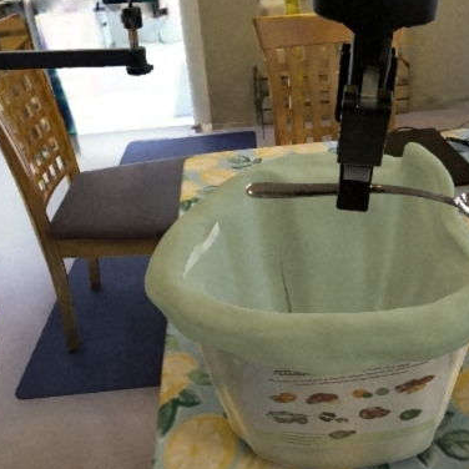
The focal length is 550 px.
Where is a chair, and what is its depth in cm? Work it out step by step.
Position in the image: (287, 28)
Edges: (300, 13), (311, 136)
Apparent span = √((311 − 300)² + (136 − 13)²) = 123 px
Physical span ≈ 34.4 cm
Distance from the camera = focal length × physical span ÷ apparent span = 550 × 34.4 ÷ 123 = 153.8 cm
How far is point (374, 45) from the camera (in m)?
0.309
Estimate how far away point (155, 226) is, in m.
1.503
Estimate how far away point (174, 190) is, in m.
1.639
